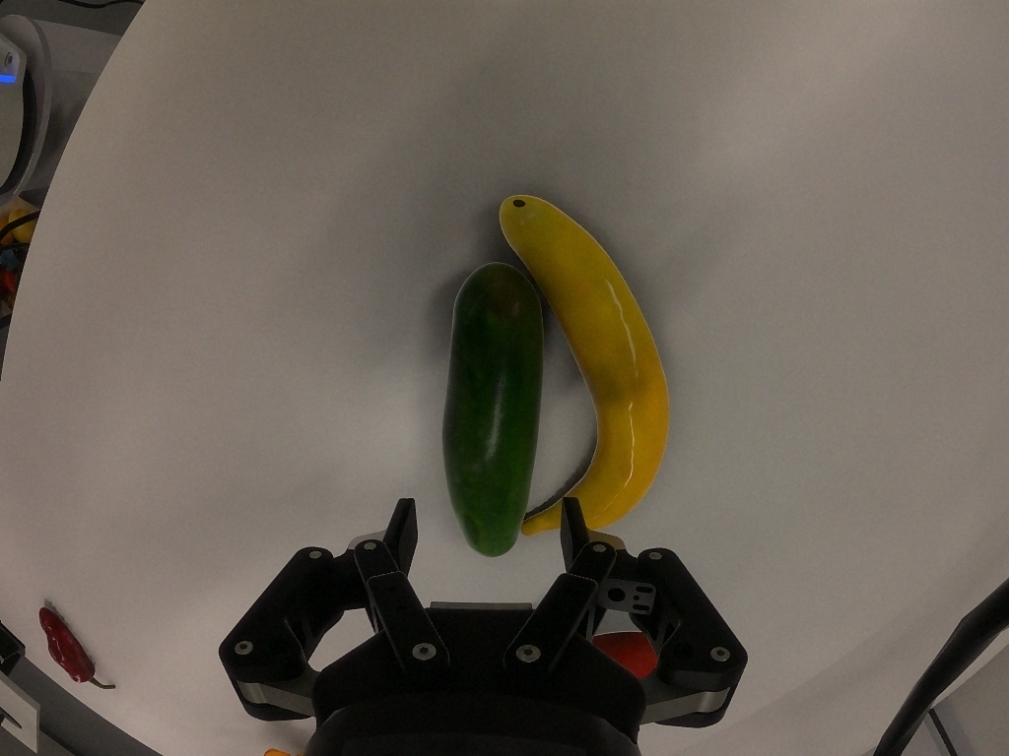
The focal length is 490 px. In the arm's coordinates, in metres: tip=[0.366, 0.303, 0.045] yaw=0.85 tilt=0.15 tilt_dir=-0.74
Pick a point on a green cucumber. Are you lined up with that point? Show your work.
Green cucumber: pixel (512, 329)
Spot straight below the gripper: (490, 475)
Offset right in the image ≈ 0.010 m
Offset up in the image ≈ 0.072 m
Image right, in the arm's axes = (cos(yaw), sin(yaw)) = (cos(0.85), sin(0.85)) = (0.660, 0.751)
Image up, in the arm's axes = (-sin(yaw), cos(yaw)) = (-0.751, 0.660)
Move = offset right × image right + offset up × image up = 0.010 × (0.660, 0.751) + 0.072 × (-0.751, 0.660) = (-0.047, 0.055) m
Goal = tip + move = (0.366, 0.303) + (-0.047, 0.055) = (0.319, 0.358) m
Length of the move = √((-0.047)² + 0.055²) = 0.072 m
Lined up (within 0.02 m)? 0.072 ≥ 0.02, so no
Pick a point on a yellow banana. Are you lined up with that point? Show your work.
Yellow banana: pixel (599, 296)
Spot straight below the gripper: (490, 475)
Offset right in the image ≈ 0.047 m
Offset up in the image ≈ 0.086 m
Image right, in the arm's axes = (cos(yaw), sin(yaw)) = (cos(0.85), sin(0.85)) = (0.660, 0.751)
Image up, in the arm's axes = (-sin(yaw), cos(yaw)) = (-0.751, 0.660)
Move = offset right × image right + offset up × image up = 0.047 × (0.660, 0.751) + 0.086 × (-0.751, 0.660) = (-0.034, 0.092) m
Goal = tip + move = (0.366, 0.303) + (-0.034, 0.092) = (0.332, 0.395) m
Length of the move = √((-0.034)² + 0.092²) = 0.098 m
Lined up (within 0.02 m)? 0.098 ≥ 0.02, so no
